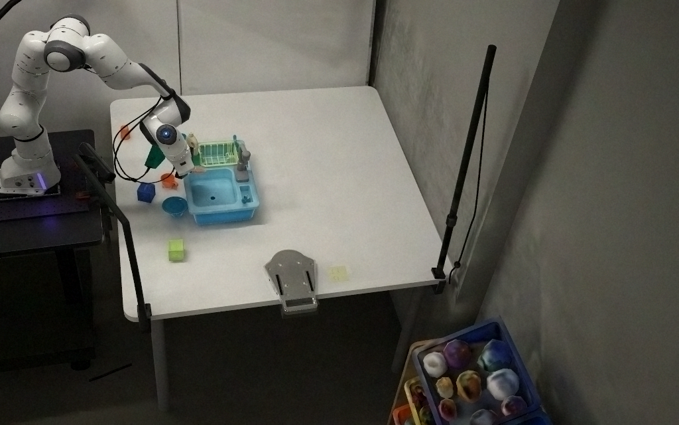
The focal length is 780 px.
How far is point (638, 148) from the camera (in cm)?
200.0
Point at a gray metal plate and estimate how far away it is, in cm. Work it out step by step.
Location: (298, 282)
Edge pixels: (271, 285), (315, 281)
Apparent size = √((315 - 271)² + (285 - 281)²) = 44 px
Physical size ≈ 16.0 cm
Depth = focal length × physical size / apparent size = 780 × 16.0 / 44 = 283.6 cm
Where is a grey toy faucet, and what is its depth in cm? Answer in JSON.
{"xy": [244, 156], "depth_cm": 286.2}
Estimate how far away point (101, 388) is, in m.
3.282
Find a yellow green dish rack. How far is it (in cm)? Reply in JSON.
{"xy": [232, 142], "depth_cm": 318.2}
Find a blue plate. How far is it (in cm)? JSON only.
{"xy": [173, 203], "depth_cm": 299.1}
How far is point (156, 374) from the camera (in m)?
3.052
